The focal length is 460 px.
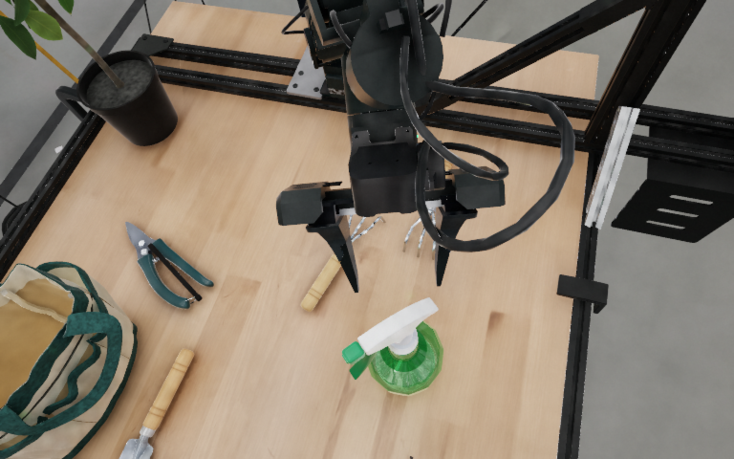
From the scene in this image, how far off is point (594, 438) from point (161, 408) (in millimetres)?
1180

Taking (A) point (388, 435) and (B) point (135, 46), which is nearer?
(A) point (388, 435)

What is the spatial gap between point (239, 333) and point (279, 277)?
82mm

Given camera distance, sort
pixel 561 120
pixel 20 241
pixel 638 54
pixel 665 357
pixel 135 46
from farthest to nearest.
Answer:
pixel 665 357 > pixel 135 46 > pixel 20 241 > pixel 638 54 > pixel 561 120

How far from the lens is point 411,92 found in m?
0.286

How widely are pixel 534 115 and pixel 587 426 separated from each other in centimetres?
99.6

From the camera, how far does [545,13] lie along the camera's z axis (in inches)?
78.43

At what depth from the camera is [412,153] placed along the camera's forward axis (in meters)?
0.340

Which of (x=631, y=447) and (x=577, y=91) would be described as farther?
(x=631, y=447)

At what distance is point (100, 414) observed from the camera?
51.2 centimetres

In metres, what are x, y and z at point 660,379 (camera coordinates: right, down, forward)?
(0.827, 0.421, 1.302)

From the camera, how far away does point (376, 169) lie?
32.4cm

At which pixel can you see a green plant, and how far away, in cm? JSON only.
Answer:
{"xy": [148, 119], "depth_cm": 65.9}

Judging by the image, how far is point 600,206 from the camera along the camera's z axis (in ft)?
1.873

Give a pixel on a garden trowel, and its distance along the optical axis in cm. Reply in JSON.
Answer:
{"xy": [161, 403], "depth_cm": 51.5}

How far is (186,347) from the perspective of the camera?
1.830 ft

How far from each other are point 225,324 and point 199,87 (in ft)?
1.318

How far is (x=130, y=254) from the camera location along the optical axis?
624mm

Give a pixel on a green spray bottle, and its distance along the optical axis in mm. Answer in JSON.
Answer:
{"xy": [407, 362], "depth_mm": 452}

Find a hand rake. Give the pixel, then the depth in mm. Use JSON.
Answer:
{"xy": [311, 303], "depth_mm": 551}

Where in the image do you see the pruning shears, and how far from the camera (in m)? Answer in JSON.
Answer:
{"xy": [148, 248], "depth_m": 0.614}

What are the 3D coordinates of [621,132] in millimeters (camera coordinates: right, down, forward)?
(298, -113, 541)
